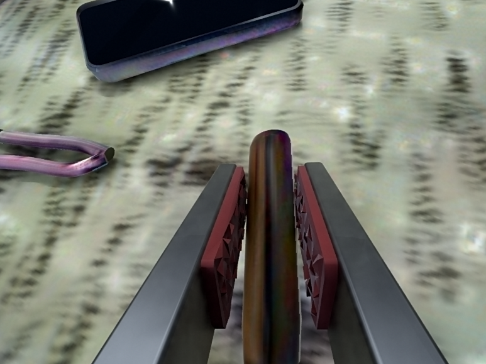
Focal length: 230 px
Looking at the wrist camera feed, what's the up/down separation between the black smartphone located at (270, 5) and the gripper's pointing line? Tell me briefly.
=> Should be 7.1 cm up.
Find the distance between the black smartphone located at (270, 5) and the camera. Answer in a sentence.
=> I'd estimate 14.6 cm.
